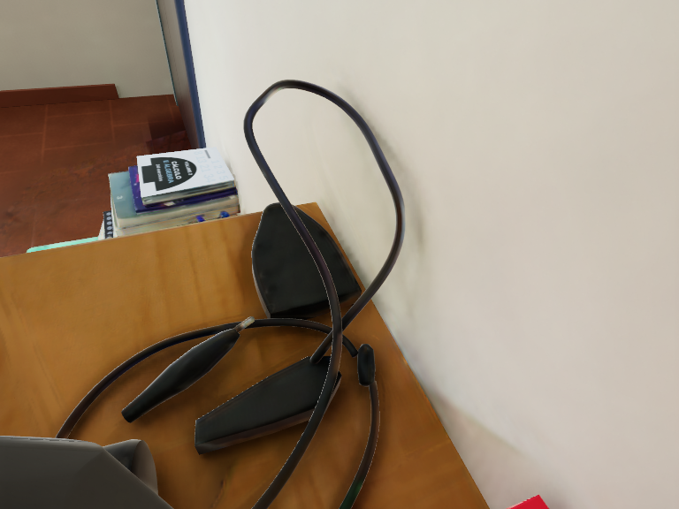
> How far off is the point at [342, 441] from the black electrical connector at [316, 382]? Answer in cm. Leave out the unit.
3.2
> The book at [193, 175] and the point at [384, 482]: which of them is farther from the lens?
book at [193, 175]
> Quick one: depth of the black electrical connector at [316, 382]? Answer in cm. Leave out the unit.
20.0
> Roughly how far is the point at [384, 482] from the book at [193, 175] in the actual scene? Answer in cm. Leave out the unit.
62.2
> Which of the two, the point at [288, 81] or the point at [316, 503], is further from the camera?
point at [288, 81]
